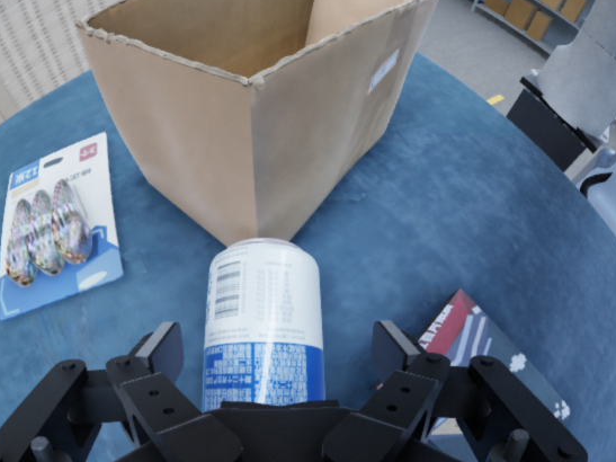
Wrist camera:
<question>Still short of pixel 560,296 after the jaws advance 4 centimeters straight ahead?</question>
<answer>yes</answer>
<question>what in-plane offset gets the end effector aligned with pixel 238,269 in the wrist cam view
Use cm.</question>
<answer>left 1.9 centimeters, then up 2.8 centimeters</answer>
<question>Is pixel 521,237 left or right of the robot hand?</question>
<answer>right</answer>
